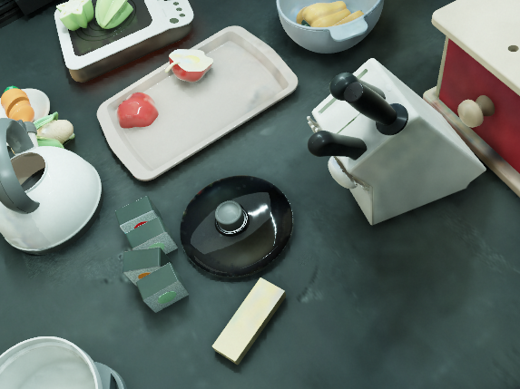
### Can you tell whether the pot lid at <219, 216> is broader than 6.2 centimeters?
Yes.

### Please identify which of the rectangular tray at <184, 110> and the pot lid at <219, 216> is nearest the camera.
pot lid

